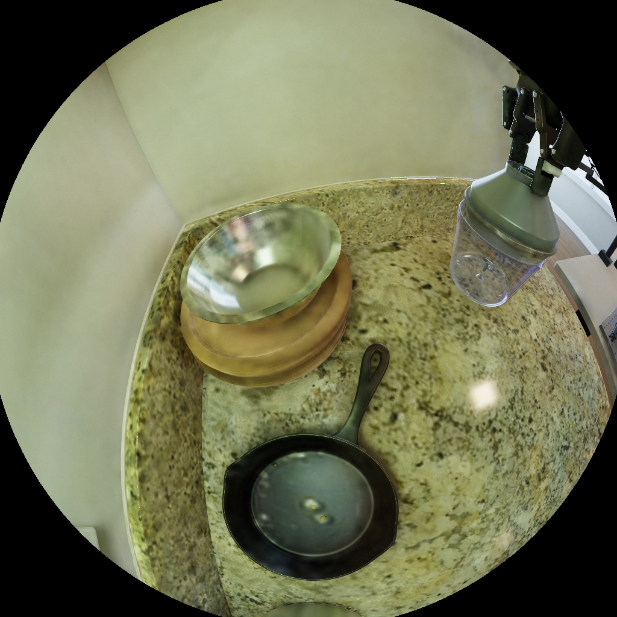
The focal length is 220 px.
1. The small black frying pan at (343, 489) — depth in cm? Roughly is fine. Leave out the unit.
16
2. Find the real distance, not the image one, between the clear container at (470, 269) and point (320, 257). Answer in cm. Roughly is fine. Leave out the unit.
19
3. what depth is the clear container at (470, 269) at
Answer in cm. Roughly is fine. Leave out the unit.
21
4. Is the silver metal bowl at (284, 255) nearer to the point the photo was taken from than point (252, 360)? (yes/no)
No
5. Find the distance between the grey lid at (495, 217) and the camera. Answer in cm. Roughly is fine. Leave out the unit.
15
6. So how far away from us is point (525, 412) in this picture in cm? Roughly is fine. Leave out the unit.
15
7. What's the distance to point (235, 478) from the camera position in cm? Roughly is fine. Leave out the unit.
16
